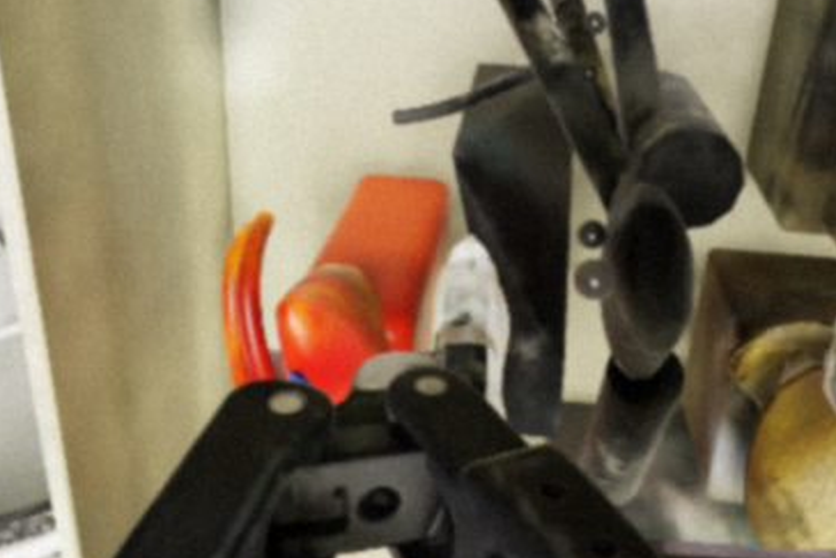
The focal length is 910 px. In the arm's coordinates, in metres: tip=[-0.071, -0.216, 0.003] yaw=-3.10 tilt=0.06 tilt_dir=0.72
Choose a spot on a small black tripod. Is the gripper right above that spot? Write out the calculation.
Small black tripod: at (639, 184)
Going straight down, the gripper lands at: (635, 222)
Gap right in the image ≈ -0.003 m
Gap up in the image ≈ 0.018 m
Image right, in the arm's axes = (cos(yaw), sin(yaw)) = (cos(-3.10), sin(-3.10)) = (-0.999, -0.042)
Image up, in the arm's axes = (-sin(yaw), cos(yaw)) = (0.042, -0.999)
Move = gap right × image right + gap up × image up = -0.003 × (-0.999, -0.042) + 0.018 × (0.042, -0.999) = (0.004, -0.018) m
Target = tip + move = (-0.071, -0.216) + (0.004, -0.018) = (-0.067, -0.234) m
Length of the move = √(0.004² + (-0.018)²) = 0.018 m
Lined up (within 0.02 m)? 0.018 < 0.02, so yes
